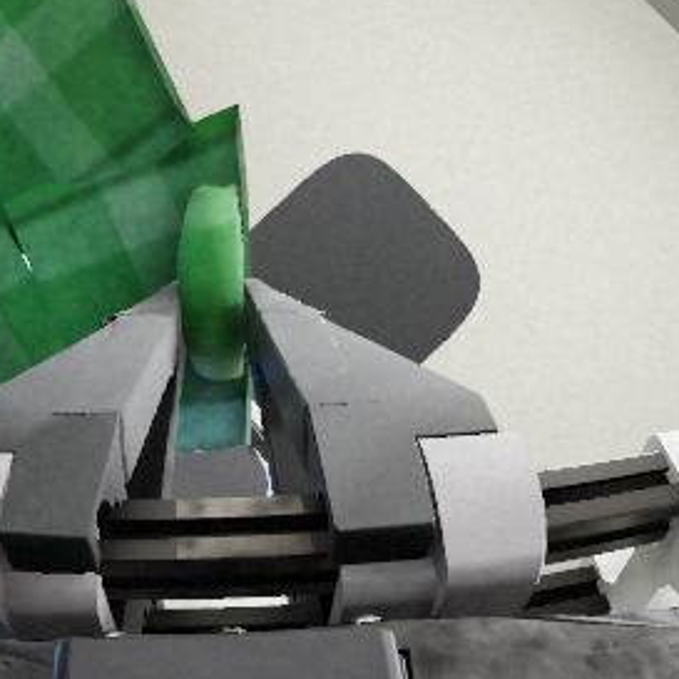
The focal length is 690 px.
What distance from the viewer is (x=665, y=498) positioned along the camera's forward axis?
9.1 centimetres

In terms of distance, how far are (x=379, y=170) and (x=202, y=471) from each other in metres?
0.716

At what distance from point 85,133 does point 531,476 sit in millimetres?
119

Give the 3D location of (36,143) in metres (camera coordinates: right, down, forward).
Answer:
(-0.069, -0.045, 0.144)

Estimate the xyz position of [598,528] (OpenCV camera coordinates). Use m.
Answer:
(0.036, 0.026, 0.089)

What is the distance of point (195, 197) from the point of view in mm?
145

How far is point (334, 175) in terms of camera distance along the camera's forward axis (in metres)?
1.452

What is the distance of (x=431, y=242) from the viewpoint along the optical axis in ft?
4.687

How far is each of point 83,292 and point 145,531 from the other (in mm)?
87

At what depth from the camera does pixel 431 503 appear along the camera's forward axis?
78mm

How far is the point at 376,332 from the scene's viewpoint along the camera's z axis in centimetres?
145.1

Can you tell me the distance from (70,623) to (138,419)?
1.27 inches

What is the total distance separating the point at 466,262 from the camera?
1.420 m

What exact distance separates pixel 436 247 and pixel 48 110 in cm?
132.1

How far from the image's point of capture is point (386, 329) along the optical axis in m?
1.448

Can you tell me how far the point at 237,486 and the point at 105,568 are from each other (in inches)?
52.62

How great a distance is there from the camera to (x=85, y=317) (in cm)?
15.7

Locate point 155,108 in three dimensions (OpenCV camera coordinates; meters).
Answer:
(-0.039, -0.050, 0.141)
